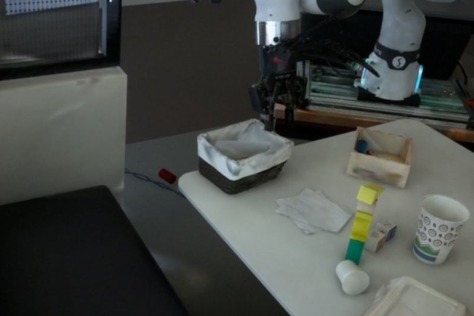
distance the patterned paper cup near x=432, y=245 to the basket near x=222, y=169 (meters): 0.44
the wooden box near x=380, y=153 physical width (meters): 0.13
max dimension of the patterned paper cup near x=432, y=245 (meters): 0.13
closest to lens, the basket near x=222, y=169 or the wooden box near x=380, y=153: basket
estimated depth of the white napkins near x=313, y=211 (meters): 1.29
